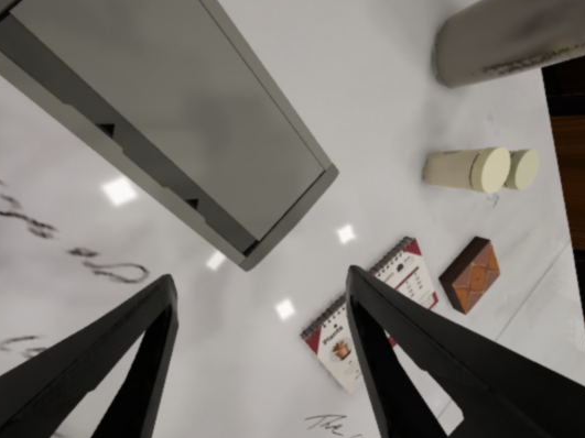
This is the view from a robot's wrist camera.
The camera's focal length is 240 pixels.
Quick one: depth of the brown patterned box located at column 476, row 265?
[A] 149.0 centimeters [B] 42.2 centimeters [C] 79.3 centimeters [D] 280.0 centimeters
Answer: B
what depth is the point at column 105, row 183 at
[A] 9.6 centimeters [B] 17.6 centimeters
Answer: B
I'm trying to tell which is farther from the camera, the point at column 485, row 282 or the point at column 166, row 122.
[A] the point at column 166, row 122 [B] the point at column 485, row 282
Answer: B
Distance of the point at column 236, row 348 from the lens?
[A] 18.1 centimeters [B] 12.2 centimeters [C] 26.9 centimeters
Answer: C
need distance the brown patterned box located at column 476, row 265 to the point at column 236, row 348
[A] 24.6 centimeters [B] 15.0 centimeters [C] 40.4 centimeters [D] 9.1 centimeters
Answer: C
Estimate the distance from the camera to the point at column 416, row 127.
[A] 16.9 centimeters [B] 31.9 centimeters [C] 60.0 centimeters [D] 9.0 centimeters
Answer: B
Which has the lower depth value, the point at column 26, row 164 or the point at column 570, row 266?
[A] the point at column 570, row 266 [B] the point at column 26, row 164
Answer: B
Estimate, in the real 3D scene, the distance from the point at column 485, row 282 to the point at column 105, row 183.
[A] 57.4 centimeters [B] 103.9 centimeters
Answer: A
